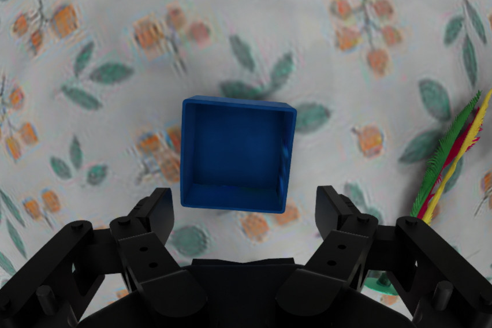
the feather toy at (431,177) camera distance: 20.7 centimeters
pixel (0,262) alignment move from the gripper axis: left 28.7 centimeters and down 12.2 centimeters
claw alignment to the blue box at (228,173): left 1.1 centimeters and up 0.0 centimeters
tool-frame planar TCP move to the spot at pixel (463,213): right 21.4 centimeters and down 5.7 centimeters
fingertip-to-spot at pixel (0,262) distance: 31.9 centimeters
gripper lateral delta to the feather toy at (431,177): right 14.6 centimeters
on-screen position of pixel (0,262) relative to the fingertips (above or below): below
